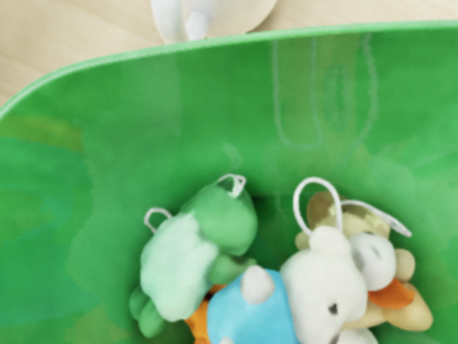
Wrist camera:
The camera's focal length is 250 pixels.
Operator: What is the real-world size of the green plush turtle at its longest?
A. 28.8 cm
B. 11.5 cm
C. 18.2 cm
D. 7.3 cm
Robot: D. 7.3 cm
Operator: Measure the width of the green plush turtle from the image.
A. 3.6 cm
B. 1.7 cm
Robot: A. 3.6 cm
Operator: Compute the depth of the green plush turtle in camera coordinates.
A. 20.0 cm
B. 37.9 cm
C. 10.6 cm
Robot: C. 10.6 cm
